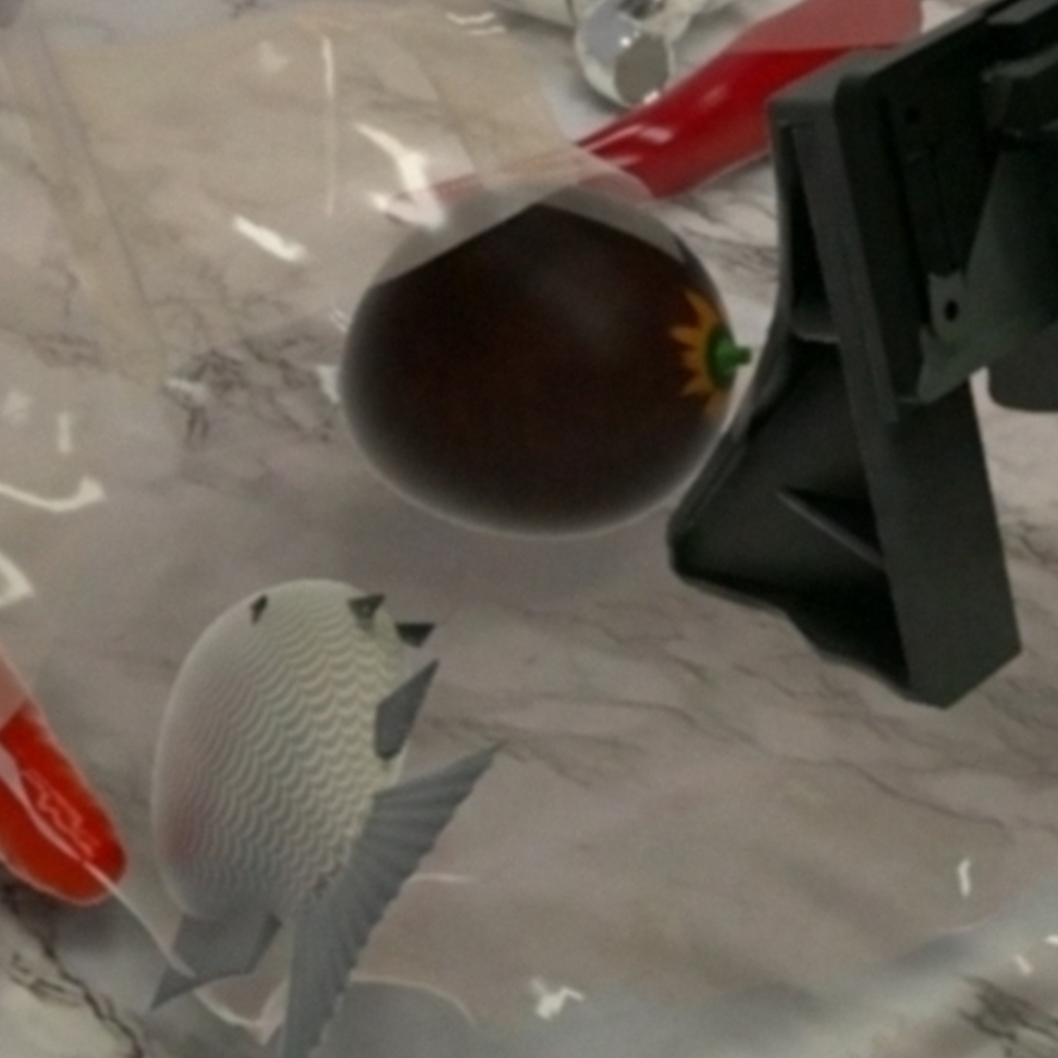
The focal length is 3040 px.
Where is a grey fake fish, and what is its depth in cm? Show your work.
Location: (280, 820)
Endpoints: (164, 1005), (393, 621)
Size in the image = √((393 − 164)² + (1005 − 621)²) = 447 px
True size ≈ 7.6 cm
Distance from the camera = focal length × true size ÷ size in the image = 3040 × 7.6 ÷ 447 = 51.7 cm
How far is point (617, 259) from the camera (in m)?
0.616
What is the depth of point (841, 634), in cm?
50.5
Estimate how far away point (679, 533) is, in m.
0.539
